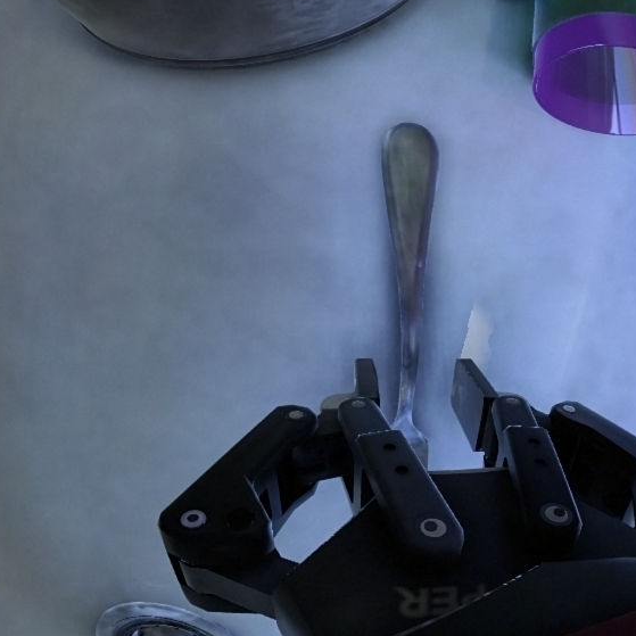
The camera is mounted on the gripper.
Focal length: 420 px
Does pointing the jaws straight at the purple inner cup at (592, 54) require an upward or a downward shift in the gripper camera image? Tell me briefly.
=> Shift up.
How far from the tips of my gripper is the fork at (421, 163) in meters? Round it. Tell me briefly.
=> 0.09 m in a straight line.
For the TCP to reach the point at (608, 328), what translation is needed in the TCP frame in meters? Round it. Tell me briefly.
=> 0.11 m right, 0.02 m up and 0.02 m forward in the hand's frame.
Determine if the end effector, advanced 0.1 m along its pointing direction, would still be short of the purple inner cup at (592, 54).
=> no
